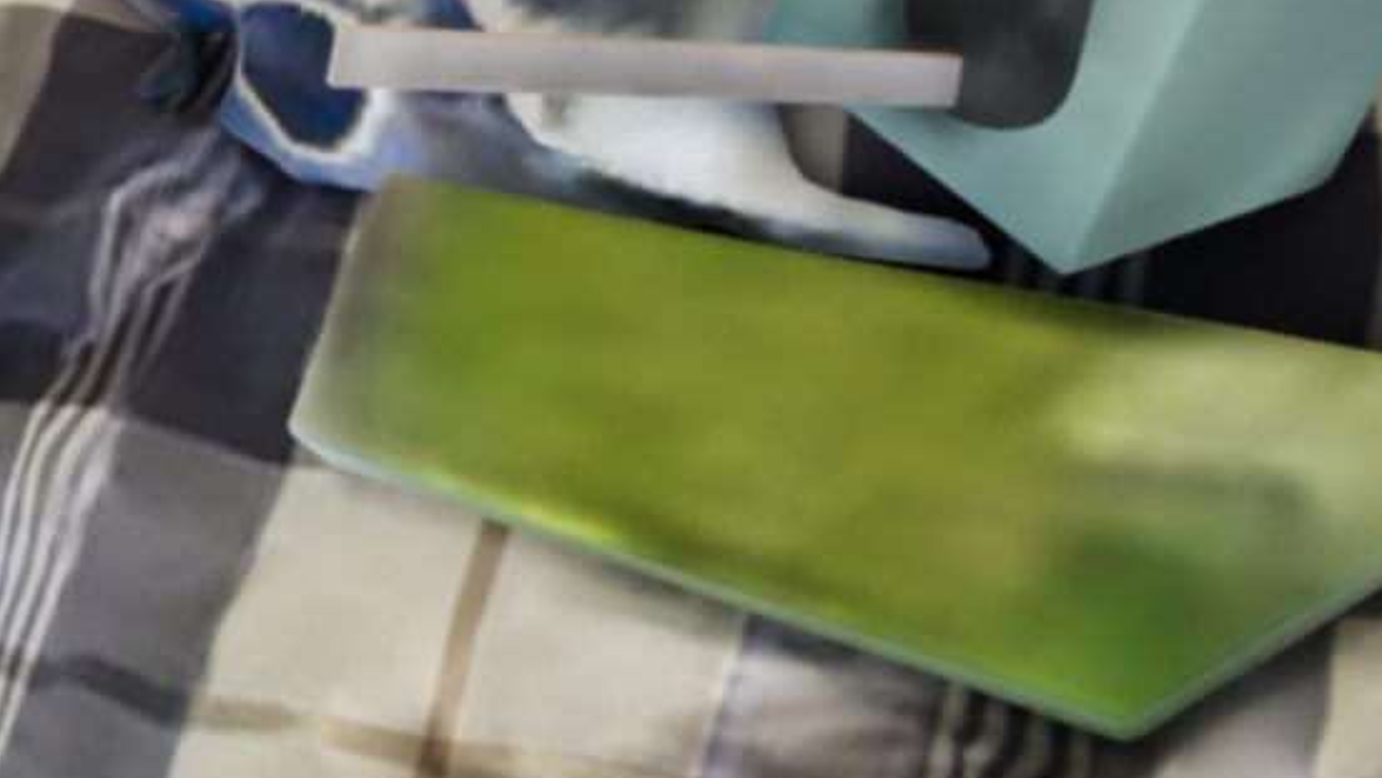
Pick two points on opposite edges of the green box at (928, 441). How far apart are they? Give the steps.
Physical span: about 10.0 cm
Endpoints: (889, 657), (958, 278)
Span in pixels = sqrt((958 - 889)^2 + (657 - 278)^2) = 385 px
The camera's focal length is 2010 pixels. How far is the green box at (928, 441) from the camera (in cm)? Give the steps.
Depth = focal length * physical span / span in pixels = 2010 * 10.0 / 385 = 52.2 cm
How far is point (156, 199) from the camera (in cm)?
67.3
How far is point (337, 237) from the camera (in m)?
0.64
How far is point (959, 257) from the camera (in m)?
0.56
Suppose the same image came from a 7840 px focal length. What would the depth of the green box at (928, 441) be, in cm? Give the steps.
Depth = focal length * physical span / span in pixels = 7840 * 10.0 / 385 = 203.6 cm
